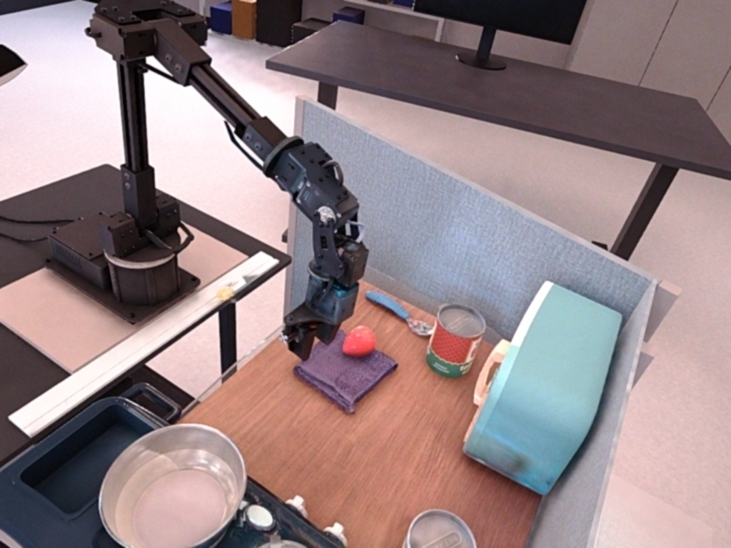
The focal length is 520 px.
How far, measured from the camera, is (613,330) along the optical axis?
612 mm

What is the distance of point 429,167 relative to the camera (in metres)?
0.80

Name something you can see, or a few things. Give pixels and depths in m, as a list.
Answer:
- red tomato sauce can [455, 340]: 0.678 m
- silver metal bowl [170, 500]: 0.486 m
- red rounded toy [363, 337]: 0.689 m
- teal toy microwave [507, 432]: 0.550 m
- blue handled metal spoon [414, 324]: 0.795 m

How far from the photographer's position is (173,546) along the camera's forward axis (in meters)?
0.46

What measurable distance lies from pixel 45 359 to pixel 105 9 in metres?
0.43

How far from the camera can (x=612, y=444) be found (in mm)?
421

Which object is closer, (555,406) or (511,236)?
(555,406)

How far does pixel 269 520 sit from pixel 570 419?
0.31 m

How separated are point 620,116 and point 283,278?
4.282ft

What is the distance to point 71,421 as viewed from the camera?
541 millimetres

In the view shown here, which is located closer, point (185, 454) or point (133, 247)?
point (185, 454)

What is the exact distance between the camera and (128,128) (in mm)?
602

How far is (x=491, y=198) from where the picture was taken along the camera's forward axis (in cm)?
74.5

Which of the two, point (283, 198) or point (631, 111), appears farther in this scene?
point (283, 198)

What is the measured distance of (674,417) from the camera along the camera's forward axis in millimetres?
1690

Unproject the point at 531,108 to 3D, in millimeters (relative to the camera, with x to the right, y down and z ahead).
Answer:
(533, -531, 1667)

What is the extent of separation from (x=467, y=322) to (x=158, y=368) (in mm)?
1162

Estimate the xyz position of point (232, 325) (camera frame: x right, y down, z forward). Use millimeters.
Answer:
(-265, 103, 1033)
